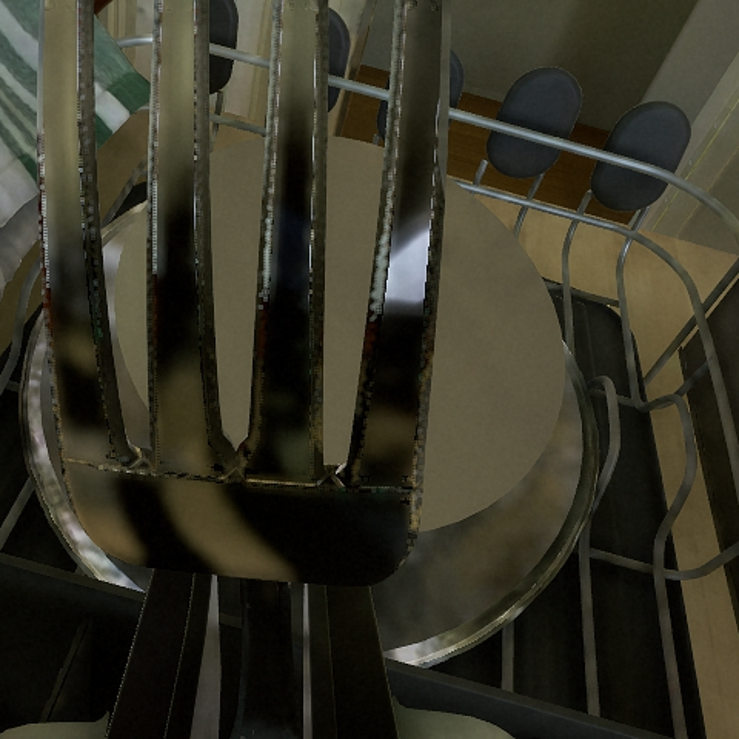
How far ahead of your fingertips is the dishrack seen at (645, 133), counting only the way the gripper faces? In mm, please. The approach-axis offset between the TCP and the dishrack seen at (645, 133) is 314 mm.
lateral offset of the dishrack seen at (645, 133) from the gripper fingers? In mm, please. The side offset from the fingertips to the dishrack seen at (645, 133) works out to 191 mm to the right.
In the gripper's frame of reference, is the dishrack seen at (645, 133) up or down from the jaws' axis, and how much? In mm, please. Seen from the wrist camera, the dishrack seen at (645, 133) sits off the gripper axis vertically, at 62 mm up.
